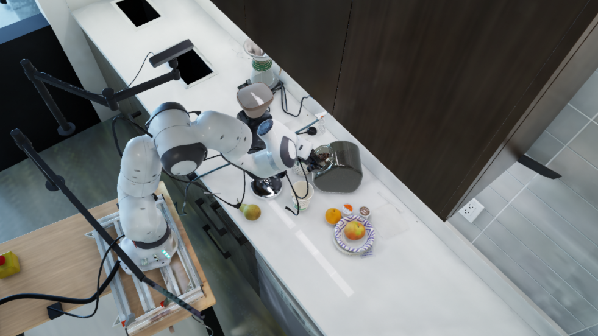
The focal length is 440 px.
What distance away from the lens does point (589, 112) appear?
986 millimetres

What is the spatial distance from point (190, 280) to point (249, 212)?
1.082ft

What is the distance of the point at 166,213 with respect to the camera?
177.7 cm

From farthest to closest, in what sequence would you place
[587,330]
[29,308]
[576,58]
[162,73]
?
[162,73]
[29,308]
[587,330]
[576,58]

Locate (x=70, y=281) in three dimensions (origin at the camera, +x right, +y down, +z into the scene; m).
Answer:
(-0.853, 0.424, 1.635)

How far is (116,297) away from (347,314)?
0.830 meters

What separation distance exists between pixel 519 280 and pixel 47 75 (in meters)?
1.891

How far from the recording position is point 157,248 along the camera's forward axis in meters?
1.571

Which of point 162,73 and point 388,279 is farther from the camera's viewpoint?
point 162,73

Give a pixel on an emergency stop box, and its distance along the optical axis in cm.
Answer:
(10, 263), 160.3 cm

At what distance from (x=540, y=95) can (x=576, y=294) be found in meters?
0.906

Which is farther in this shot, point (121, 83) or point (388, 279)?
point (121, 83)

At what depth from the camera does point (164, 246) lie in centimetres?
158.2

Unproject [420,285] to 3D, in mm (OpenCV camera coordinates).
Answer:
(446, 433, 1607)

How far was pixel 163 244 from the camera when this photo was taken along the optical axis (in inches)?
62.04

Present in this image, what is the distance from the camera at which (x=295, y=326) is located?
6.277ft

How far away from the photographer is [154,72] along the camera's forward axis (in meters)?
2.121

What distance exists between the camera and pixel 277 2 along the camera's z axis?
1.165 m
